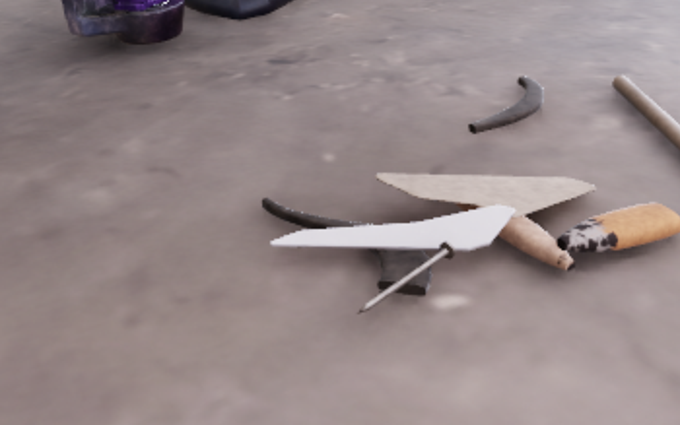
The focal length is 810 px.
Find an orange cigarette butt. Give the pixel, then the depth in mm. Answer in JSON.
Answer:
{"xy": [603, 235], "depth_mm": 179}

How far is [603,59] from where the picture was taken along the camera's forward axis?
31.0cm

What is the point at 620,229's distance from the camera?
181 millimetres

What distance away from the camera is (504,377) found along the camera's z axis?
0.15 metres

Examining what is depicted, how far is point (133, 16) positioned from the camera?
358 mm

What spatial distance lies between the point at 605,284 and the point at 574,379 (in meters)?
0.03

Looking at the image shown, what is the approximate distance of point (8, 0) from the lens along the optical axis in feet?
1.56

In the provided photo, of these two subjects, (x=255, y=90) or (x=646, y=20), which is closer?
(x=255, y=90)

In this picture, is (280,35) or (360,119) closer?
(360,119)

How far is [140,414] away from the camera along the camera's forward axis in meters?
0.15

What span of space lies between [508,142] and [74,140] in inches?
5.59

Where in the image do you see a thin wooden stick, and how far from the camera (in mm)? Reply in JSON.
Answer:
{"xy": [659, 117], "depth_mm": 242}

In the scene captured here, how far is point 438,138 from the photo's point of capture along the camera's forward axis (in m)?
0.25

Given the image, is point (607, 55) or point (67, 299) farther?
point (607, 55)

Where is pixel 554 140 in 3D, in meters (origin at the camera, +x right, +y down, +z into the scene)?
(0.065, -0.022, 0.245)

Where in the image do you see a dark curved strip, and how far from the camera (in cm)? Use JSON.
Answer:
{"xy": [527, 101], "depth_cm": 26.5}

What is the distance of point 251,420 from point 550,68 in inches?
8.11

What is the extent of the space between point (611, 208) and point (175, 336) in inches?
4.41

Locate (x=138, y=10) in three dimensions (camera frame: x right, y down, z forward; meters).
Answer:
(-0.089, -0.089, 0.356)

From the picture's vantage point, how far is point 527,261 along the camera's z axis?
18.6 cm

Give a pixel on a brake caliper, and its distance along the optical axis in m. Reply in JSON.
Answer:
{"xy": [105, 2], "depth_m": 0.370}

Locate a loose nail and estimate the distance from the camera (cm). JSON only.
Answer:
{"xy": [405, 280], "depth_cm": 17.2}
